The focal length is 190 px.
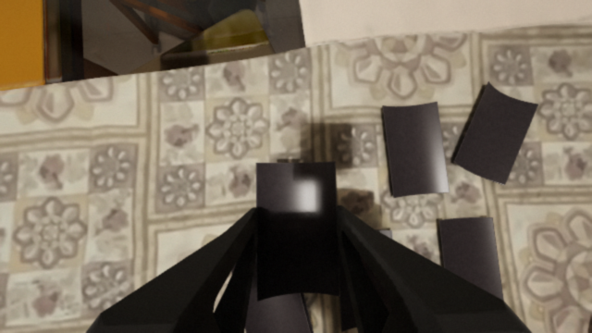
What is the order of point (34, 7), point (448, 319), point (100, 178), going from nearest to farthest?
1. point (448, 319)
2. point (100, 178)
3. point (34, 7)

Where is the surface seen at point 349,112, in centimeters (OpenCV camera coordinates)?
(4.9, -4.9, 17.5)

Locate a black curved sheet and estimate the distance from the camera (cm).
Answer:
(306, 227), 12.0 cm

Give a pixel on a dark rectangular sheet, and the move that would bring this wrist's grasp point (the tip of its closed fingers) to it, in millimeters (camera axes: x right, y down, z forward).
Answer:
[486, 158], offset (174, -37, 59)

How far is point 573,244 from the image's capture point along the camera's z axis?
17.2 cm

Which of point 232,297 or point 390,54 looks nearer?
point 232,297

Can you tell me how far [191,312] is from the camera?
0.147 feet

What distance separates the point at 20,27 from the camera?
0.18 meters

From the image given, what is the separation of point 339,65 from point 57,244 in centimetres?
28.2

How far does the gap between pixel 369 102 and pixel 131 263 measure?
0.806 feet

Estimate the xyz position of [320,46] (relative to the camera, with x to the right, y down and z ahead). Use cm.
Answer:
(2.3, -11.0, 17.6)

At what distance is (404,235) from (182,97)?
23.3cm

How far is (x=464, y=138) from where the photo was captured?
0.17 metres

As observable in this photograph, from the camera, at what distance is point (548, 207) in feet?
0.58

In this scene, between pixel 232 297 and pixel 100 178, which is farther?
pixel 100 178

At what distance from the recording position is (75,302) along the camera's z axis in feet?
0.50

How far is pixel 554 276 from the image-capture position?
16.9cm

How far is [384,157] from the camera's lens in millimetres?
173

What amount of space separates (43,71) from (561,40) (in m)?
0.49
